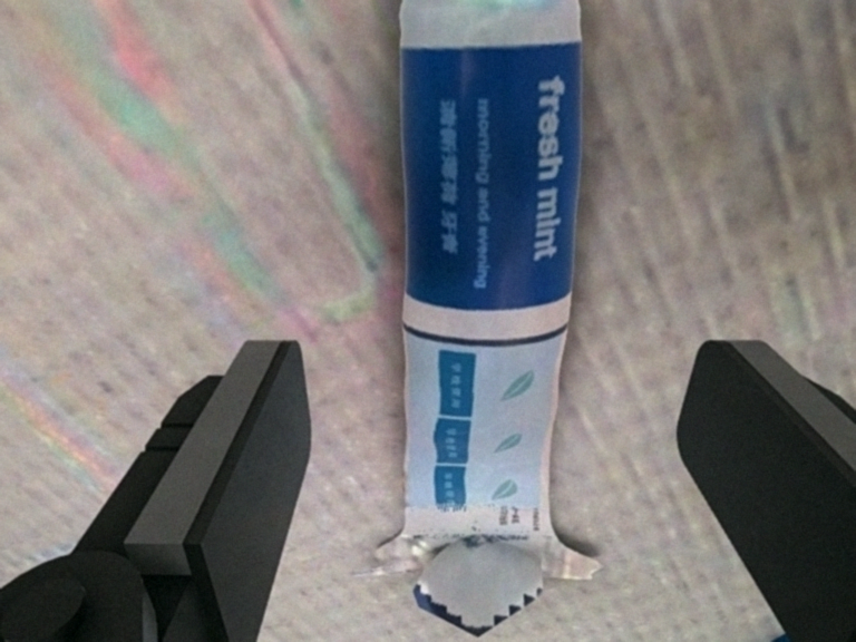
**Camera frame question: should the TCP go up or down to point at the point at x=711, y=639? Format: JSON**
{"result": "down"}

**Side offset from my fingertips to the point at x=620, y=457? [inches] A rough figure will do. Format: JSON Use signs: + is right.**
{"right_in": 2}

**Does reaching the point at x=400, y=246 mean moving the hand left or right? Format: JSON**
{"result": "left"}

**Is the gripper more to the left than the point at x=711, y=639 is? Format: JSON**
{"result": true}

